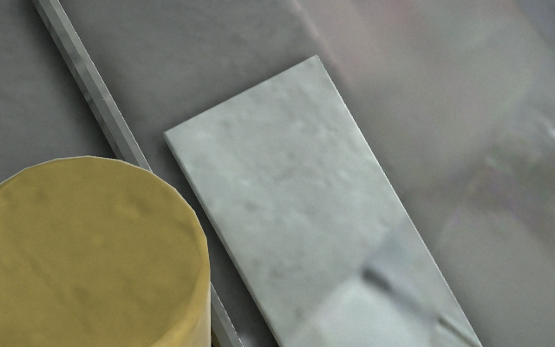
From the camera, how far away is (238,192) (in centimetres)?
48.1

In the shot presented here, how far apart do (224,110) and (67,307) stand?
0.426 feet

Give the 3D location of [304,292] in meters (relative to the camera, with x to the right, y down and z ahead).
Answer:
(0.008, 0.035, 0.463)

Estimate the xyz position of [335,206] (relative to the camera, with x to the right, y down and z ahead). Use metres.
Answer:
(0.017, 0.010, 0.479)

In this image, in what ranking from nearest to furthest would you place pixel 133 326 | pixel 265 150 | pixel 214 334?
1. pixel 133 326
2. pixel 214 334
3. pixel 265 150

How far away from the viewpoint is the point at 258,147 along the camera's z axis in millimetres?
490

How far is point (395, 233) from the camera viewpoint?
0.475 metres

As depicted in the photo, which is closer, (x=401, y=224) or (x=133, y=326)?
(x=133, y=326)

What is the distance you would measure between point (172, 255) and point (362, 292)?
0.089 m

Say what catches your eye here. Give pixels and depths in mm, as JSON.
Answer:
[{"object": "flat pale rectangular sheet", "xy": [266, 180], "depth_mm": 484}]

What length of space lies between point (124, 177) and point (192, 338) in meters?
0.045

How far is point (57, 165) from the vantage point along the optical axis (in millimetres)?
404

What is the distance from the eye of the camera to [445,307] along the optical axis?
0.463 metres

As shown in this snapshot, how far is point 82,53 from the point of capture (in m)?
0.504

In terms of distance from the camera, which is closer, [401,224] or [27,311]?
[27,311]

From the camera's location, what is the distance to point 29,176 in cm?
40.2

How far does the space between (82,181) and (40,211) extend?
0.044 ft

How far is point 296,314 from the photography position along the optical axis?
1.505 feet
